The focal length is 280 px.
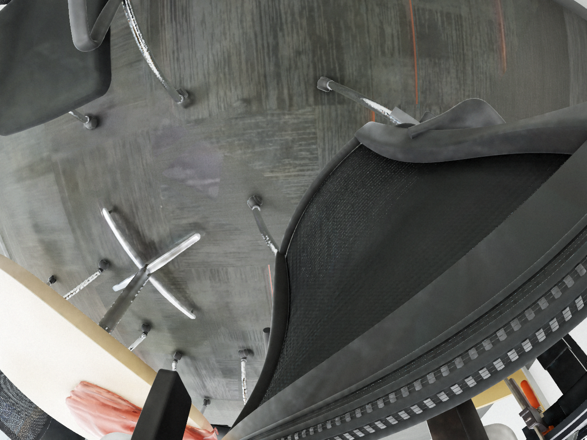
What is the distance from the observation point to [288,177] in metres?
0.981

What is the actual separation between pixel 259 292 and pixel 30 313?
94.0cm

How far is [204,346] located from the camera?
1356 mm

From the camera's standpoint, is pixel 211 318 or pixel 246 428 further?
pixel 211 318

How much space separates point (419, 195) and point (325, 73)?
0.743m

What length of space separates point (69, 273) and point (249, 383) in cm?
126.0

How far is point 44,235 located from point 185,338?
1.001 meters

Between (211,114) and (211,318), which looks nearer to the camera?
(211,114)

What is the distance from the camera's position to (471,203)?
13.4 centimetres

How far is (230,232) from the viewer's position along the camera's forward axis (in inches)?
42.17

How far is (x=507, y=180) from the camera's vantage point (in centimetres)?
11.2

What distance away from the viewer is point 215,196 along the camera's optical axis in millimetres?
1012

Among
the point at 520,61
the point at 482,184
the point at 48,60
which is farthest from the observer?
the point at 520,61

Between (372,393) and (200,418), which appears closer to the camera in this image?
(372,393)

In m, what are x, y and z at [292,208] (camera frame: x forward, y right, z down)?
(1.030, -0.003, -0.042)

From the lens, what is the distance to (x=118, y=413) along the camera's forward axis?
0.383m

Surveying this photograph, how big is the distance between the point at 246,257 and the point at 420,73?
0.978m

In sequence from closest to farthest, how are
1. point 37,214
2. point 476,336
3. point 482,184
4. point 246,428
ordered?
point 476,336, point 246,428, point 482,184, point 37,214

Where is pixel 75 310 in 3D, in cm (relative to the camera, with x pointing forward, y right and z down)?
(34.3, -36.2, 14.9)

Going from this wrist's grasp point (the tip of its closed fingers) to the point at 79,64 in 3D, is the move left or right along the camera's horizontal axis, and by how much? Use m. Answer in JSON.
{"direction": "left", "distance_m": 0.432}

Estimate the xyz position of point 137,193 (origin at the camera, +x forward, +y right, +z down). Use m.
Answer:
(1.006, -0.638, -0.108)

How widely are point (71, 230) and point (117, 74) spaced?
803mm

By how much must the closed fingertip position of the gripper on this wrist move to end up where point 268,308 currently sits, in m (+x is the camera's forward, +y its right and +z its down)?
(1.135, -0.120, 0.353)

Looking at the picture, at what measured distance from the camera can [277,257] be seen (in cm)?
57.2

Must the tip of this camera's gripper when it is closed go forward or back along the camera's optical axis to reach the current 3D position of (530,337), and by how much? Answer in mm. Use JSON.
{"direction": "back", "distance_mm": 58}

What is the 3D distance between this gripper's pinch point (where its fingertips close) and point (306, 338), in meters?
0.184

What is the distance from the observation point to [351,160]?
479 millimetres
